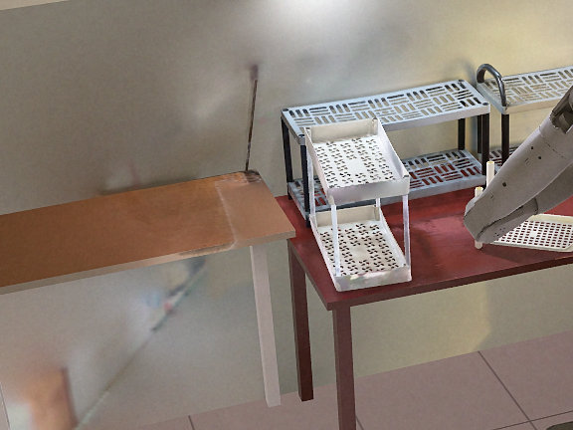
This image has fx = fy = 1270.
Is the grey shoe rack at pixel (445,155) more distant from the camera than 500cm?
nope
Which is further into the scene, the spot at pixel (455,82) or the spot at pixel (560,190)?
Between the spot at pixel (455,82) and the spot at pixel (560,190), the one lying at greater depth is the spot at pixel (455,82).
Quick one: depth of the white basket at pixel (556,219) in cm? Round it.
From the lens, the white basket at pixel (556,219) is about 355cm away.
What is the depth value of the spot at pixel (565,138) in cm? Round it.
The spot at pixel (565,138) lies at roughly 289cm from the camera.
